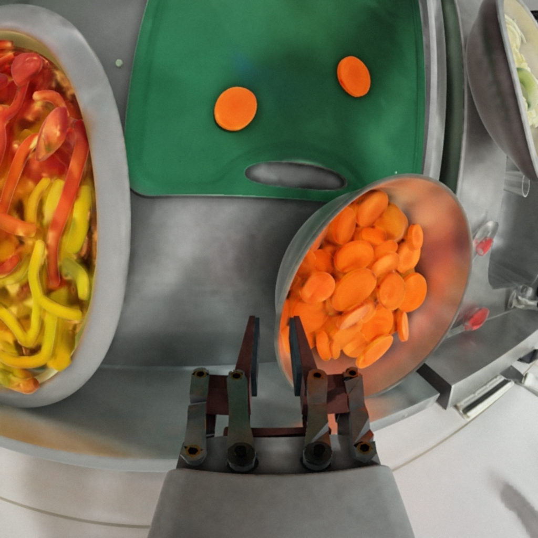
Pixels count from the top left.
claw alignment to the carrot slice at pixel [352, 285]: Right 6.7 centimeters; up 2.0 centimeters
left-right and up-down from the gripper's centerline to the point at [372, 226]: Right 9.5 centimeters; up 6.3 centimeters
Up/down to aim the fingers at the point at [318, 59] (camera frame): Up
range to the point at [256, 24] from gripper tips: 26.5 centimeters
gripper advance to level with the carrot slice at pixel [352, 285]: 3.4 centimeters
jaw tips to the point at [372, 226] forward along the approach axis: 7.5 centimeters
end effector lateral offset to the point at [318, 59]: Right 4.3 centimeters
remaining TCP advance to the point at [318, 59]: 8.6 centimeters
